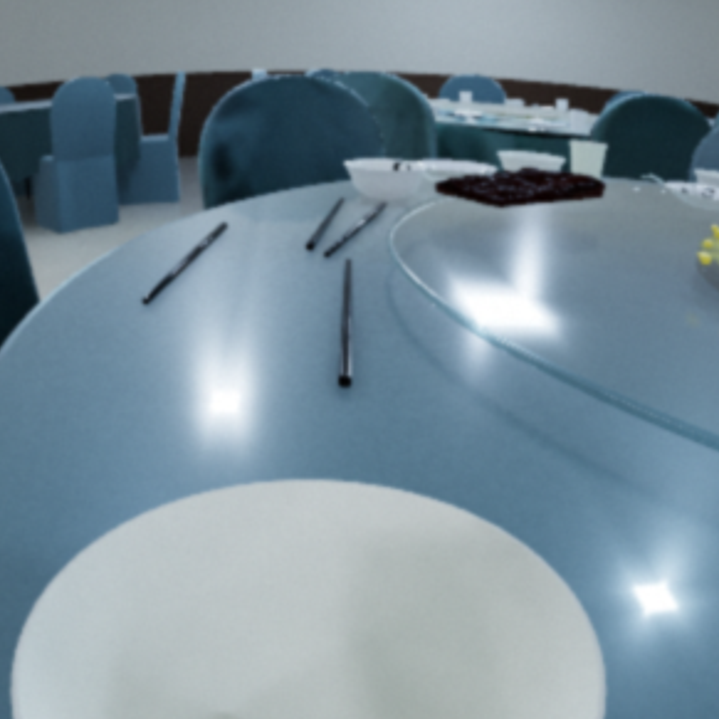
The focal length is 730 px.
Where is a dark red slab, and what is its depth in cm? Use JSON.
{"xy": [589, 186], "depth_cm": 88.3}
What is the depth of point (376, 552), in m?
0.11
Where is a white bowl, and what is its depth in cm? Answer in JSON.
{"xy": [399, 174], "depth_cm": 93.2}
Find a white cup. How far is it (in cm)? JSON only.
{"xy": [396, 688], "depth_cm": 11.4}
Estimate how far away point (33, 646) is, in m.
0.08
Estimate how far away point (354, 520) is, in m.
0.11
